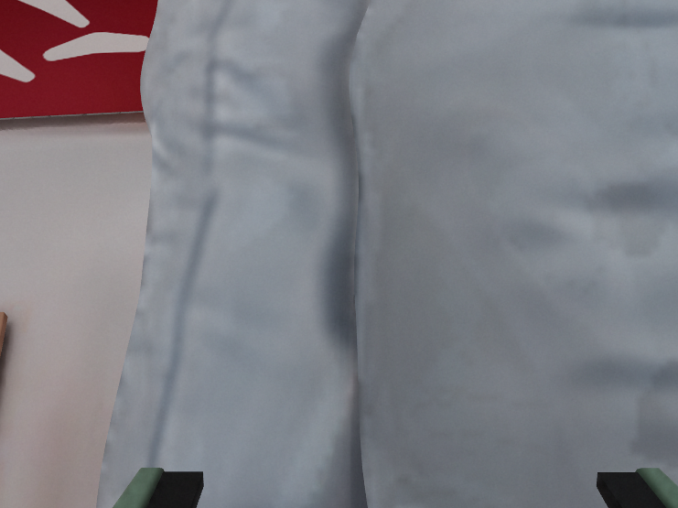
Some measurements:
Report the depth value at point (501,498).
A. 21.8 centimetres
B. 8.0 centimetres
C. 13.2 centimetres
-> A
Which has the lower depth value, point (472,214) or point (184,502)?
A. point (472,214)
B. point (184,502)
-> B
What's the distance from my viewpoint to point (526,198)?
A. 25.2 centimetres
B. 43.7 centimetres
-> A
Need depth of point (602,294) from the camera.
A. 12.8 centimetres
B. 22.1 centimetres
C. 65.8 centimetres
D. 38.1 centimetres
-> B
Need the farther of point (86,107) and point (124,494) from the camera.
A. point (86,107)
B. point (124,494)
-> A
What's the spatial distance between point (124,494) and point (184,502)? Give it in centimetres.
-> 1.1 centimetres.
